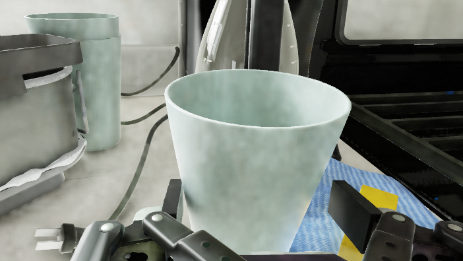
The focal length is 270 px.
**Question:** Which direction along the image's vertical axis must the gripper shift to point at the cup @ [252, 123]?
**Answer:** Up

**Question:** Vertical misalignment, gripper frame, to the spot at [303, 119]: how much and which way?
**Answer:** Up by 0.039 m

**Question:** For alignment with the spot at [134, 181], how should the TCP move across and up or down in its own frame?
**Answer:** Left by 0.092 m; down by 0.030 m

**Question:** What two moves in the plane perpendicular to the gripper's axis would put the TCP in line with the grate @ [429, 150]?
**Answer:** Right by 0.196 m; down by 0.013 m

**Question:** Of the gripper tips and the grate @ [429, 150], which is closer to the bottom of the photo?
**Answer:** The gripper tips

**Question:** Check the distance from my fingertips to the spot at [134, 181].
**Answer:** Approximately 0.119 m

